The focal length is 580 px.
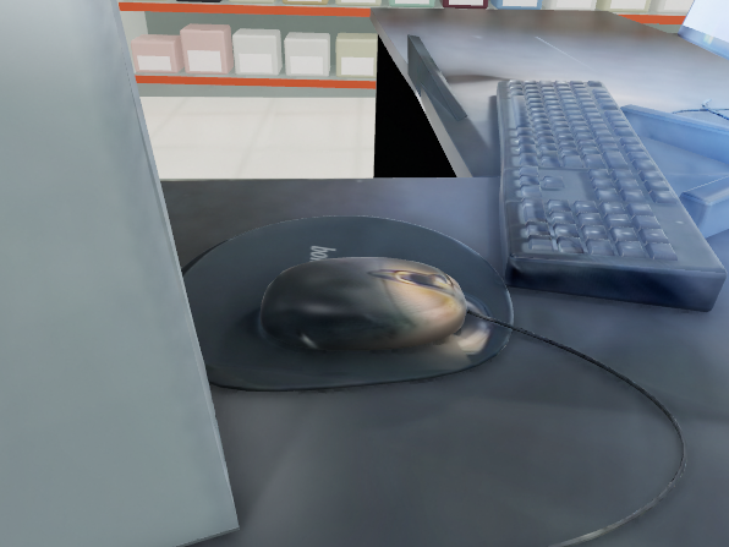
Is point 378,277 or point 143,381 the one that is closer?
point 143,381

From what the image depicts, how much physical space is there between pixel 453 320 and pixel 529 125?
0.311m

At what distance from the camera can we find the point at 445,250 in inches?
15.73

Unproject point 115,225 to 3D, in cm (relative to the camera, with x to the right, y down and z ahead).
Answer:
(-6.8, -1.3, 15.8)

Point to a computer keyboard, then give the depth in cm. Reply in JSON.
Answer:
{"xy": [599, 206], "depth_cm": 40.6}

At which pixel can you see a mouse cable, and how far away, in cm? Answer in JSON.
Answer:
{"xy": [574, 540], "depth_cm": 22.4}

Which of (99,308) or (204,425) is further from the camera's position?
(204,425)

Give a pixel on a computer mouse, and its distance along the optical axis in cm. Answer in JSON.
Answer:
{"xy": [356, 320], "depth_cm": 29.9}

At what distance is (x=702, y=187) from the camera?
0.426m

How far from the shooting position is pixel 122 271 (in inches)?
6.49

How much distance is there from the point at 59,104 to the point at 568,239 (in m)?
0.298

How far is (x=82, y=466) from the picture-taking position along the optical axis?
0.190m

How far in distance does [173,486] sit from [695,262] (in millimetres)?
303

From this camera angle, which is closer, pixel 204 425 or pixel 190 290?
pixel 204 425

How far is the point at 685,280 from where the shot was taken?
1.109 ft

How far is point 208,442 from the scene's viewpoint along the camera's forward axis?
8.03 inches

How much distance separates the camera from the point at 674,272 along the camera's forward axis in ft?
1.105

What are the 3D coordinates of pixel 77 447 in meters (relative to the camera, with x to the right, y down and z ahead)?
(-0.090, 0.055, 0.186)

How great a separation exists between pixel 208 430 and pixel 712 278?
290mm

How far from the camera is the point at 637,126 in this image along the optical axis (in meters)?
0.608
